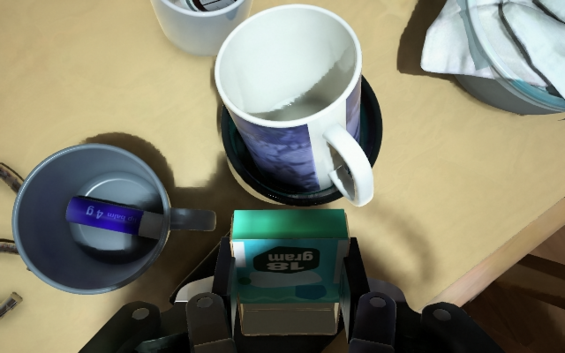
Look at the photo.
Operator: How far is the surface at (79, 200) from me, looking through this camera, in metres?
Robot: I'd estimate 0.334 metres.
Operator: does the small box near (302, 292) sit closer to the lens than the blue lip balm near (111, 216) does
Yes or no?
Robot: Yes
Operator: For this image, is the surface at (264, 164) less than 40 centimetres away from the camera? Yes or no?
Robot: Yes
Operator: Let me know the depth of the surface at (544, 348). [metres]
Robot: Its depth is about 1.226 metres.
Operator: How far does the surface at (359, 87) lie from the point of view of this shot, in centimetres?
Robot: Around 24.4 centimetres.
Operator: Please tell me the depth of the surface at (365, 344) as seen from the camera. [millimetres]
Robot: Depth: 124 millimetres.
